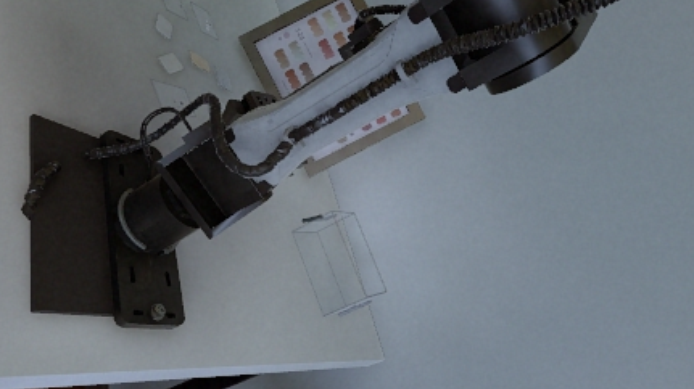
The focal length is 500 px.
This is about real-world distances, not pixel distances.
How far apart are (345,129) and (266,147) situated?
0.233 feet

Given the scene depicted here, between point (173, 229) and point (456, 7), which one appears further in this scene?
point (173, 229)

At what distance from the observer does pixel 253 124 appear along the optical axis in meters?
0.40

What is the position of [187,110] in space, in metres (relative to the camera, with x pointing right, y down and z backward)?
(-0.148, -0.078, -0.461)

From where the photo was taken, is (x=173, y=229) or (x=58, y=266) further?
(x=173, y=229)

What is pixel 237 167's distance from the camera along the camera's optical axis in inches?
14.25

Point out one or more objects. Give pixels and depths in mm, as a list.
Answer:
- clear plastic box (329,262): 709 mm
- clear packet (197,10): 793 mm

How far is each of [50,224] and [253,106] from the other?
263 millimetres

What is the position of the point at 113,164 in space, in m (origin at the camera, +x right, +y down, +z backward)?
(-0.225, -0.029, -0.478)

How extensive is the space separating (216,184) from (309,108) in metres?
0.12

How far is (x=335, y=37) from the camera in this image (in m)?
0.88

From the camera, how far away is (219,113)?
39.4 cm

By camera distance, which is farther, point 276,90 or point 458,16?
point 276,90

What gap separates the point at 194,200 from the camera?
44.1 centimetres

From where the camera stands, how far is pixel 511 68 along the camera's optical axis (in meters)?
0.31

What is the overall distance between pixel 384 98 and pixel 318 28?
0.58m

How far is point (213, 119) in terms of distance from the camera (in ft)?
1.27

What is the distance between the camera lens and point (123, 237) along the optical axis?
1.460ft
